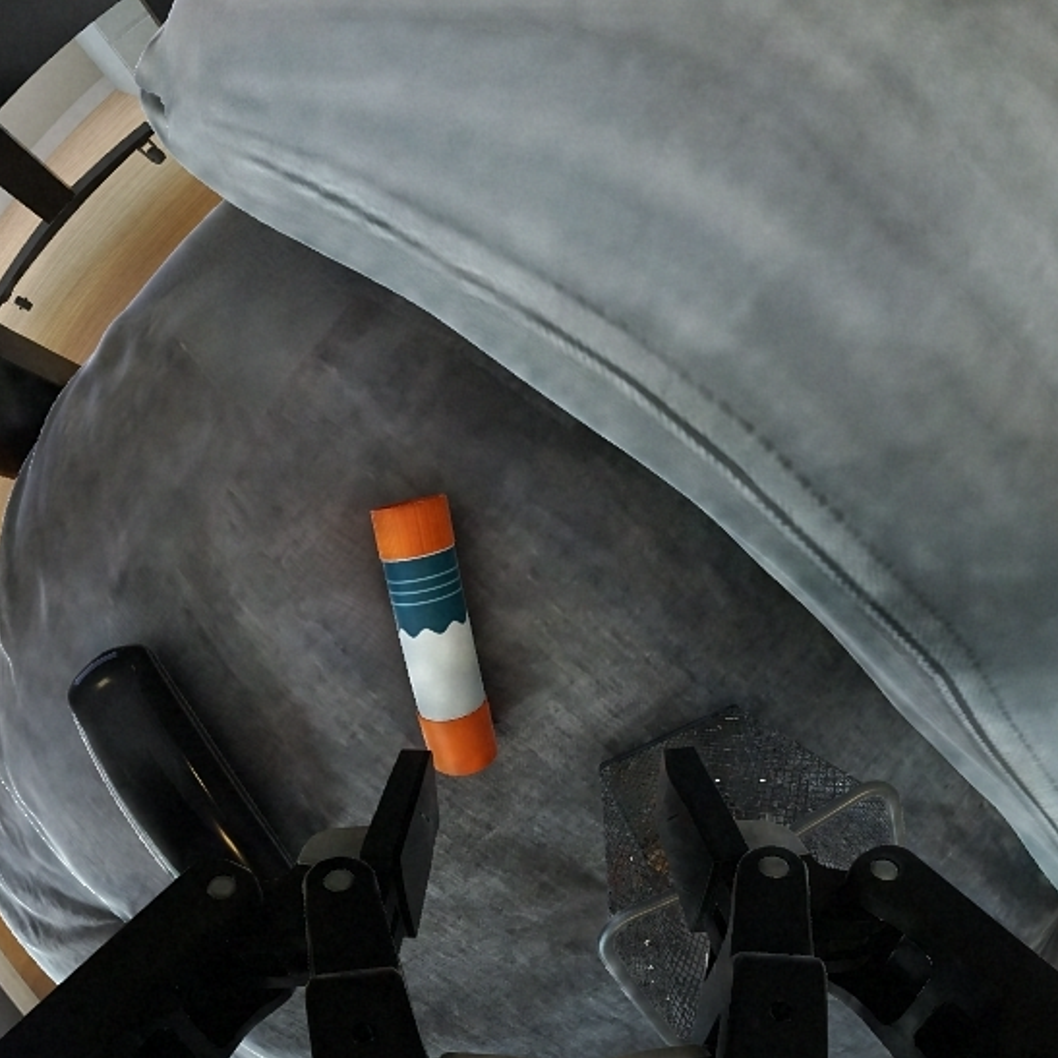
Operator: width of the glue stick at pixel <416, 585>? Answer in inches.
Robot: 1.0
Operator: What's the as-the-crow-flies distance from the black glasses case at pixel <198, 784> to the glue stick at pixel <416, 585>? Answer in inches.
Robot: 5.3
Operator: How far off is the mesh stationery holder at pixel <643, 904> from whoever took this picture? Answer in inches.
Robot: 4.6
